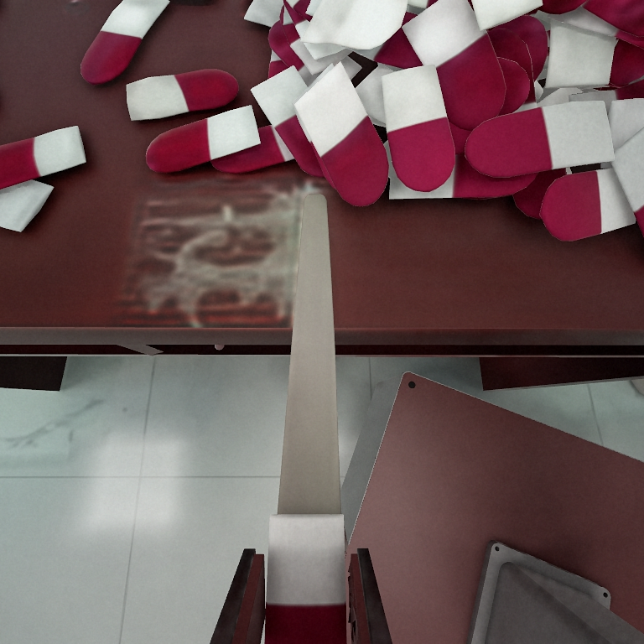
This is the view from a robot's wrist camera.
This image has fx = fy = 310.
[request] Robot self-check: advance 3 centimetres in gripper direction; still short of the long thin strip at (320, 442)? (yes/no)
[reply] no
